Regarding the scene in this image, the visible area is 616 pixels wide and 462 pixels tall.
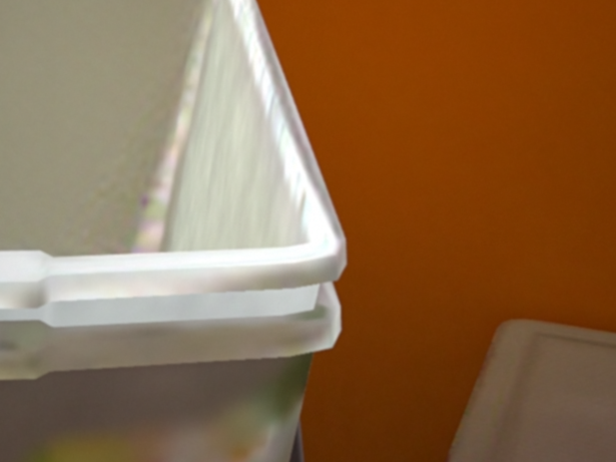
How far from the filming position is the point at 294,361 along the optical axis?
0.46m

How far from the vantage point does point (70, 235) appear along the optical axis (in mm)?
767

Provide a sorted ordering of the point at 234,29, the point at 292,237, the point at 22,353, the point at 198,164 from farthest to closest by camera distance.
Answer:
the point at 198,164
the point at 234,29
the point at 292,237
the point at 22,353

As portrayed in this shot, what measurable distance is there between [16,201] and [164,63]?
80 millimetres

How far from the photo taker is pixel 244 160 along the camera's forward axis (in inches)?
23.91

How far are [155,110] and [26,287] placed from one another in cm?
34.6

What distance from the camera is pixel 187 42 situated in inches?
29.73

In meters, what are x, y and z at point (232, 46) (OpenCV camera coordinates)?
(-0.026, -0.065, 0.679)

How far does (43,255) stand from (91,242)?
33.5 centimetres

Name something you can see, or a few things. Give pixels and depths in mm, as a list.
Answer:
- nested white bins (30, 130): 756 mm

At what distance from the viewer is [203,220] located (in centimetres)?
69.1

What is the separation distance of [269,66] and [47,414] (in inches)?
7.16

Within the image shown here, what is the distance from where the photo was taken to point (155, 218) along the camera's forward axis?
2.526 ft

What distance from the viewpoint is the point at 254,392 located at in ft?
1.51

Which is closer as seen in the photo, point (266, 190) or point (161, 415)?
point (161, 415)

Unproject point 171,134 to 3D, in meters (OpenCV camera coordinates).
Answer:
(-0.054, -0.038, 0.763)

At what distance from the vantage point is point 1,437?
453 mm

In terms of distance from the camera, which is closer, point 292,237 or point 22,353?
point 22,353
